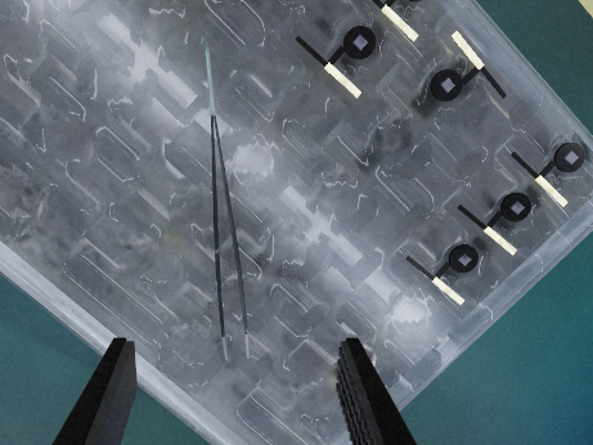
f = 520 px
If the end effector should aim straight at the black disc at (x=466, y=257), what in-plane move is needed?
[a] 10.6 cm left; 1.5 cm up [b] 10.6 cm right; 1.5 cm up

[b]

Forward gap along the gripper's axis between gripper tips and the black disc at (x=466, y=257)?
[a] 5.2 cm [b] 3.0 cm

[a]

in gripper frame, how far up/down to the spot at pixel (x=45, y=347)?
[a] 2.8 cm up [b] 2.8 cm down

[b]

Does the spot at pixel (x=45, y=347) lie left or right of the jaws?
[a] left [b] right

[a]

